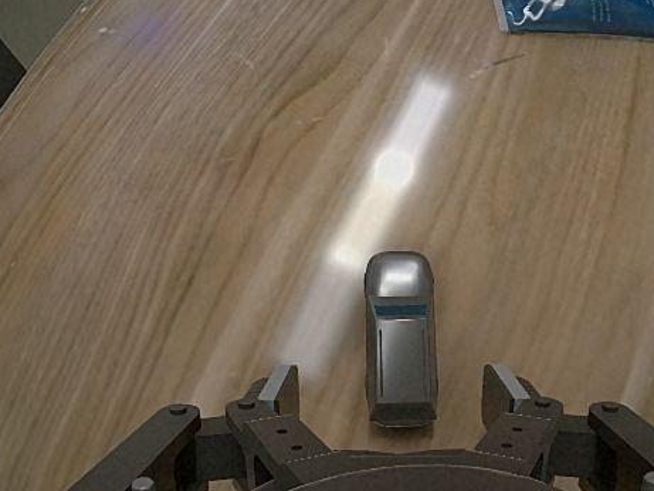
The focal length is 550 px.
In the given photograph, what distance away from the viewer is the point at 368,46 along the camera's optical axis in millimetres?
288

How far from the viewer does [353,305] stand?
238mm

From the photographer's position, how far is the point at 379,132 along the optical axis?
0.877 feet

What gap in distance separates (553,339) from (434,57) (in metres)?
0.161

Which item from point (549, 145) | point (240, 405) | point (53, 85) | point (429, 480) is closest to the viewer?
point (429, 480)

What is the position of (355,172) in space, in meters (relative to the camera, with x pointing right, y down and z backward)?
(0.013, -0.035, -0.261)

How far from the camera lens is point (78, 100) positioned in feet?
0.975

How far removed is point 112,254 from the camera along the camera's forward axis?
0.848 ft

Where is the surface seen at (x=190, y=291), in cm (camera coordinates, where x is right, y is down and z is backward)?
(-6.3, 2.1, -24.7)

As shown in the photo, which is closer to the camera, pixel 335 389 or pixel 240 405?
pixel 240 405

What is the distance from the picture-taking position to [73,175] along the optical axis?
10.96 inches

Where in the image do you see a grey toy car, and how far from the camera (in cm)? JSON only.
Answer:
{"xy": [396, 277], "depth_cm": 22.5}

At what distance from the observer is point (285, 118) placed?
0.276m

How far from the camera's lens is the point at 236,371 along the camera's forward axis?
0.763 feet

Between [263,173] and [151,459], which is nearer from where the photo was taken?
[151,459]

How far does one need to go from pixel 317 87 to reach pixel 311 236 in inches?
3.34

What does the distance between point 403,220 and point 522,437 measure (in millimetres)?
153

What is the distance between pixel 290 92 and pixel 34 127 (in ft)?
0.519
